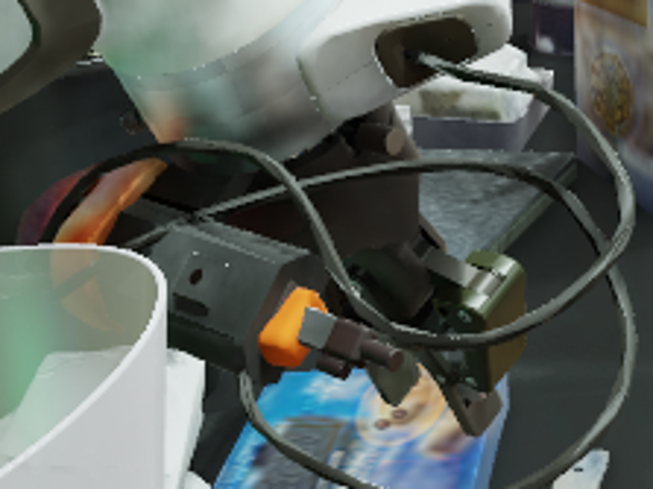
the spot at (584, 314) depth: 1034 mm
distance from camera to the spot at (522, 341): 537 mm
closer to viewer the spot at (437, 71) vs the spot at (390, 467): the spot at (437, 71)
the spot at (434, 428) distance from viewpoint: 823 mm
